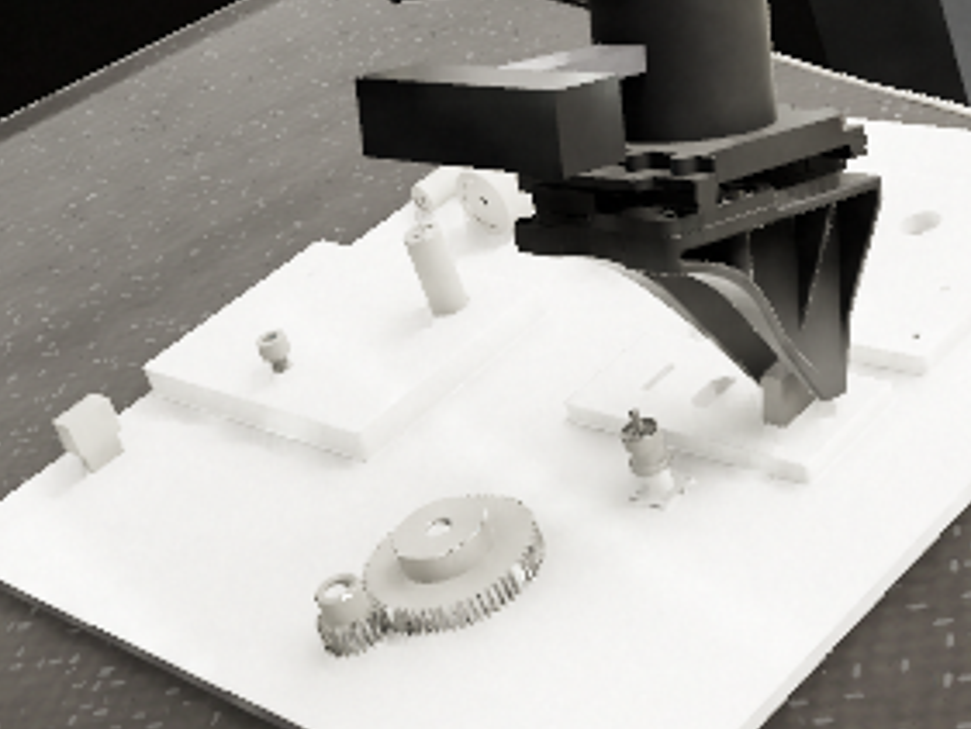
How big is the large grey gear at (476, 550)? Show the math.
Physical size ≈ 5.8 cm
Edges: (377, 600), (534, 522)
Size in pixels = √((534 - 377)² + (600 - 522)²) = 175 px
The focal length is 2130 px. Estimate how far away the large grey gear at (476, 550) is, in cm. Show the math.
Distance = focal length × physical size / size in pixels = 2130 × 5.8 / 175 = 70.6 cm
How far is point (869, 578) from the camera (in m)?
0.651
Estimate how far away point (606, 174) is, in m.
0.652
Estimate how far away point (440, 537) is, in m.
0.710
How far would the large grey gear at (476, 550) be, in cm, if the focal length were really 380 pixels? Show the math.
Distance = focal length × physical size / size in pixels = 380 × 5.8 / 175 = 12.6 cm
